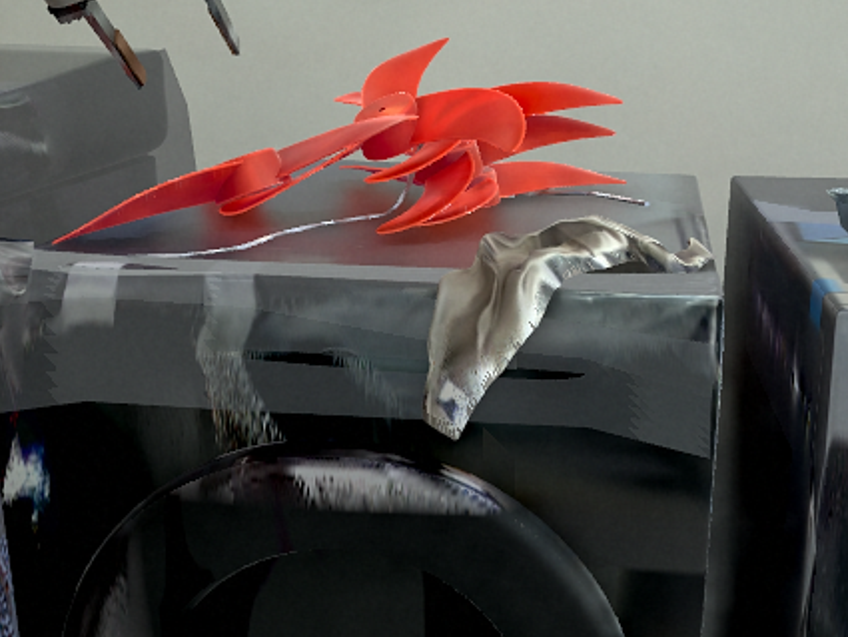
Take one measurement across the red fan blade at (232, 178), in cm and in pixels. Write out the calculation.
Physical size ≈ 31.9 cm
Endpoints: (64, 235), (418, 117)
Size in the image = √((418 - 64)² + (235 - 117)²) = 373 px
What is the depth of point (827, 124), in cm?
212.2
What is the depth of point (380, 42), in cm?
215.3
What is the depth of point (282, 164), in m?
1.015
